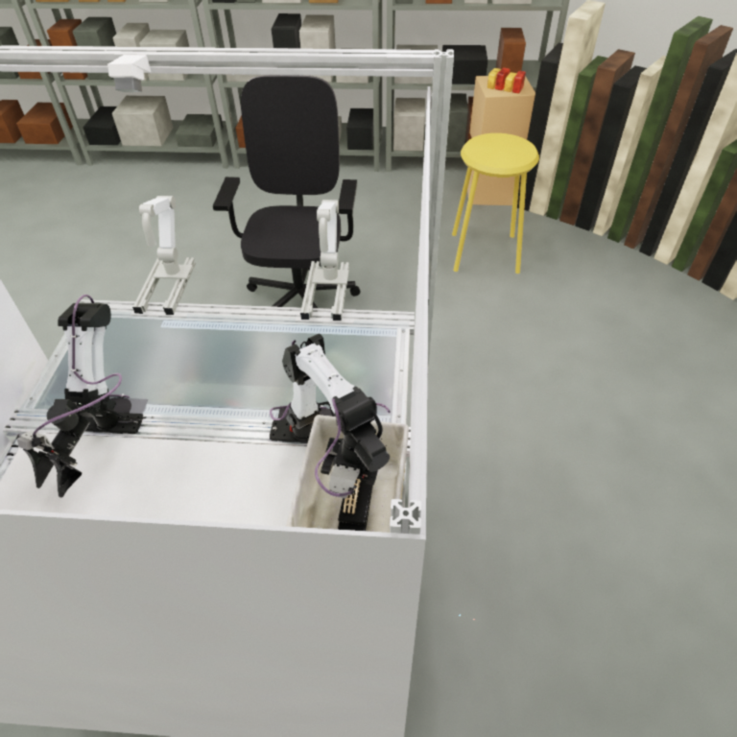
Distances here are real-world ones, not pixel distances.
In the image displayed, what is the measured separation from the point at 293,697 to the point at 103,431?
43.55 inches

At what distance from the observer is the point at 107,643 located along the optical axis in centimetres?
90.2

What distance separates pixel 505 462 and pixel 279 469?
1.25 m

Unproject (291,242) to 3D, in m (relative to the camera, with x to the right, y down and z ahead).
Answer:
(-0.378, -0.617, 2.968)

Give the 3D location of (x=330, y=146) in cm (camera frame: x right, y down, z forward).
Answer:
(-18.4, -107.6, 294.0)

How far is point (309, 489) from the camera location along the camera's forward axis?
1.59 m

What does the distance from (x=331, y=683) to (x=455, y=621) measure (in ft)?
4.39

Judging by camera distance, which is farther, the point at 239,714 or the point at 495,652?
the point at 495,652

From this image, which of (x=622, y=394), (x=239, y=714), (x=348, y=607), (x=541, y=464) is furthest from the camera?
(x=622, y=394)

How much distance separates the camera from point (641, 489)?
2.54 m

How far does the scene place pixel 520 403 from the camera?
2.87 meters

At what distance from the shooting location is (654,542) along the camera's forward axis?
7.813 ft

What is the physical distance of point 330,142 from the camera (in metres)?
2.93

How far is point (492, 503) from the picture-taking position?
2.51 meters

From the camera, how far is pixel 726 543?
2374mm

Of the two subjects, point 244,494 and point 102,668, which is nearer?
point 102,668

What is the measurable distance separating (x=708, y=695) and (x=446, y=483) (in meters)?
1.15
